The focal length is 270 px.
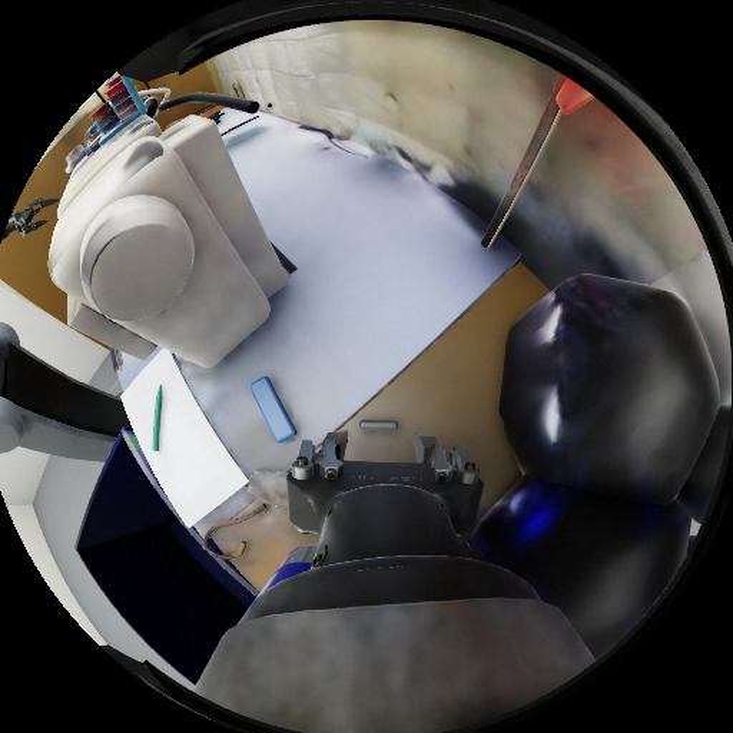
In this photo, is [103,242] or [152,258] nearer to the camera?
[103,242]

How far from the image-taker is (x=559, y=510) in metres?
0.143

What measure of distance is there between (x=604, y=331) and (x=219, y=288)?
0.306 m

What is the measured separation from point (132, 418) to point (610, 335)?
20.10 inches

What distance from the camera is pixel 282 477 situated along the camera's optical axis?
0.773 ft

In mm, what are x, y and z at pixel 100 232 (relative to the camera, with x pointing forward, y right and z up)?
(66, -120, 61)

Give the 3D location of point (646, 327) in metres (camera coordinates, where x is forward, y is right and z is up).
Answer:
(0.116, 0.206, 0.029)

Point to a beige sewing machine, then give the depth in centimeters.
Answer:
(219, 221), 15.9 centimeters

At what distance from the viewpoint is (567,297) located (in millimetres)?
197

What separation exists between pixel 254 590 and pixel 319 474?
31.0cm

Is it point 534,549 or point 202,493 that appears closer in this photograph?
point 534,549

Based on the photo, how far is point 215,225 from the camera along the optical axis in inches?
5.64

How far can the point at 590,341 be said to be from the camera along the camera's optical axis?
0.518 ft

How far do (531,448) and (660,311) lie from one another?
163 mm

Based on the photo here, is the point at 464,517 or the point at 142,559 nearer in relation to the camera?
the point at 464,517

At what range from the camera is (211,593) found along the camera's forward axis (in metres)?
0.463

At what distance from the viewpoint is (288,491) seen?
0.108 metres

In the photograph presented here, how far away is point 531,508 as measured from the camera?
16.4 cm
